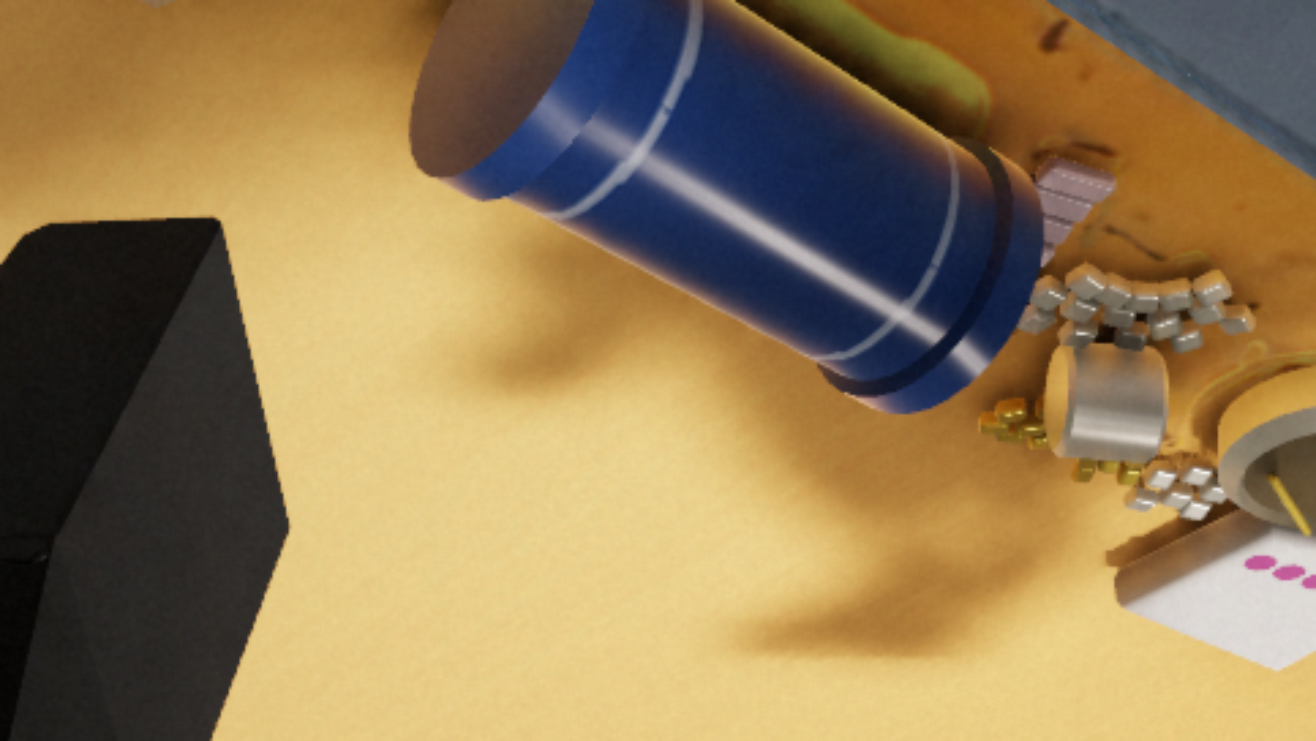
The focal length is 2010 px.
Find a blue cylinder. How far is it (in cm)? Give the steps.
Position in the image: (728, 172)
Edges: (452, 2), (1026, 302)
Size in the image = sqrt((1026 - 452)**2 + (302 - 2)**2) = 648 px
Actual size ~ 8.0 cm
Depth = focal length * actual size / size in the image = 2010 * 8.0 / 648 = 24.8 cm
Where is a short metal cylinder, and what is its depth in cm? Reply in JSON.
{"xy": [1113, 407], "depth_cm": 30.3}
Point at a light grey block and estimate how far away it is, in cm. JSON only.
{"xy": [1276, 578], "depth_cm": 35.7}
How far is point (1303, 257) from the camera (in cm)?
29.9
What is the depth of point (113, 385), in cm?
6.6
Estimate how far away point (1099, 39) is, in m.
0.261
